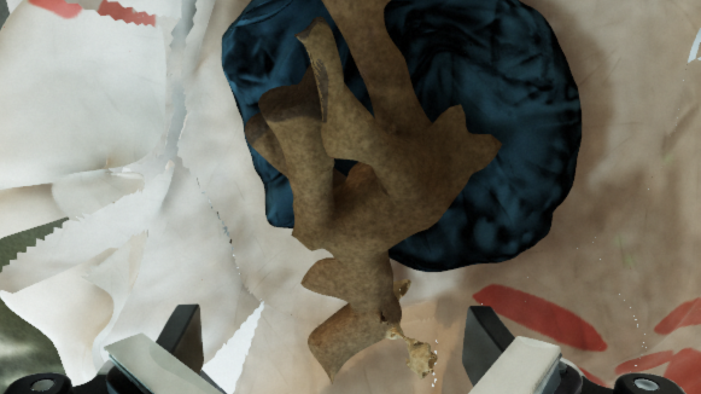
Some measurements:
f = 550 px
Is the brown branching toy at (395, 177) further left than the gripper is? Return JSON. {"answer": false}
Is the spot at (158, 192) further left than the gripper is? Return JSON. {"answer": true}
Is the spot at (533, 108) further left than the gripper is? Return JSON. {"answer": false}
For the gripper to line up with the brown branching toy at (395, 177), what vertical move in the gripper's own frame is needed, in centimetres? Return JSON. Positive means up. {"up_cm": 2.5}
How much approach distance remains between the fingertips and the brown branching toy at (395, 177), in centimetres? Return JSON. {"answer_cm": 10.6}
